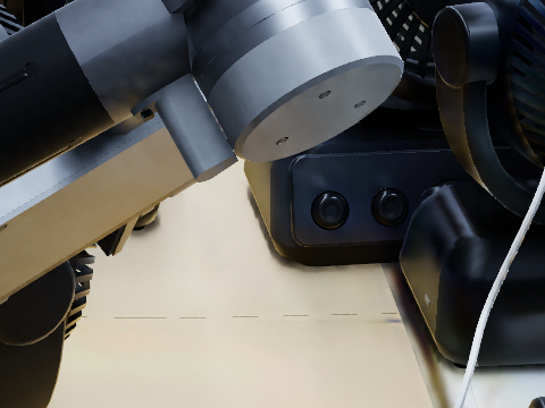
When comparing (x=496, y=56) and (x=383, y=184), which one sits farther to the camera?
(x=383, y=184)

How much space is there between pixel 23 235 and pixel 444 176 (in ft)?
1.927

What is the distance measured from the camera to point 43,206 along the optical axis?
71.1 cm

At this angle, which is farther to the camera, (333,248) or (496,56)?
(333,248)

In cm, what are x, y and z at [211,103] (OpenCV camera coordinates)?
(-1.6, -2.7, 58.8)

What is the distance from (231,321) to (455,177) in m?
0.164

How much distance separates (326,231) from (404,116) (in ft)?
0.277

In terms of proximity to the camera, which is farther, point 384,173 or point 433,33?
point 384,173

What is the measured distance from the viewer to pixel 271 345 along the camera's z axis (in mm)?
1201

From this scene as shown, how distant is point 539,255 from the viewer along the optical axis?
117.3 cm

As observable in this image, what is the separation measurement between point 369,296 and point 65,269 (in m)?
0.395

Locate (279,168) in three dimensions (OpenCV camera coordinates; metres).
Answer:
(0.004, -0.021, 1.271)

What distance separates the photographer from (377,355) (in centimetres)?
119.6

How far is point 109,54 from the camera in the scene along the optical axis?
0.585 meters

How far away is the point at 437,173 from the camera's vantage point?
128.0 cm

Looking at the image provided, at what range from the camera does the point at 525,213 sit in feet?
3.847

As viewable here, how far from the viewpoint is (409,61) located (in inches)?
49.73
